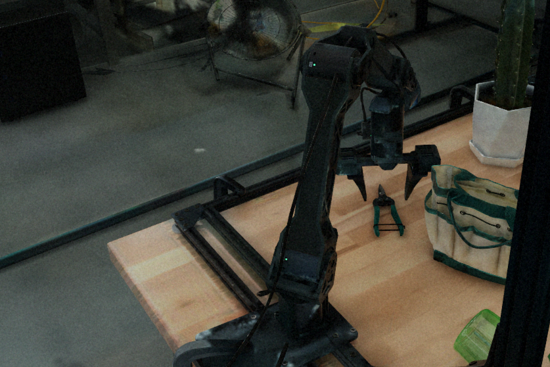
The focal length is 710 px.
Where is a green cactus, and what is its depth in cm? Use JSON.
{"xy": [514, 87], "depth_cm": 137.4}
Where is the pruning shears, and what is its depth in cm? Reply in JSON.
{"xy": [382, 193], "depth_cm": 135.7}
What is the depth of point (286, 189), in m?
1.40
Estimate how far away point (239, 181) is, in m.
2.99
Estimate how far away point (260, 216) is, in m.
1.32
